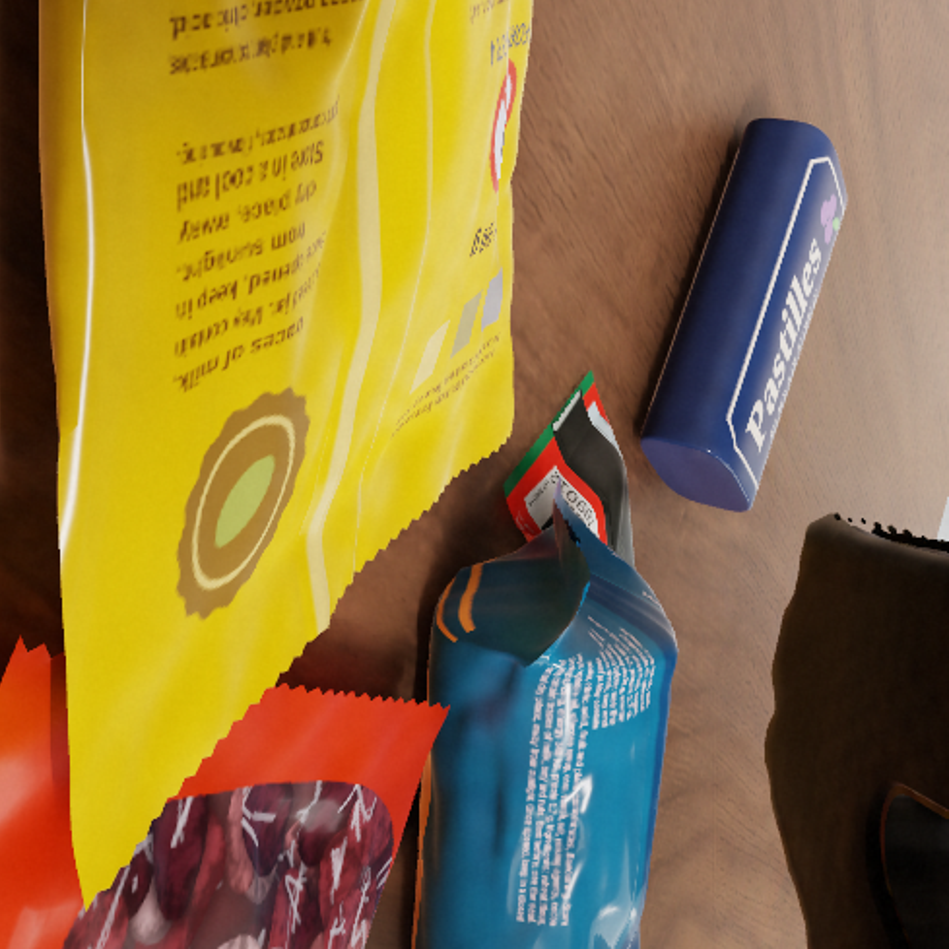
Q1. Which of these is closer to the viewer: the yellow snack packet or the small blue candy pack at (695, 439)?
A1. yellow snack packet

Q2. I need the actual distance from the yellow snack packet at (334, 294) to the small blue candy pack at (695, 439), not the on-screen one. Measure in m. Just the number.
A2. 0.162

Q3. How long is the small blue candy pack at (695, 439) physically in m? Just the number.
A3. 0.086

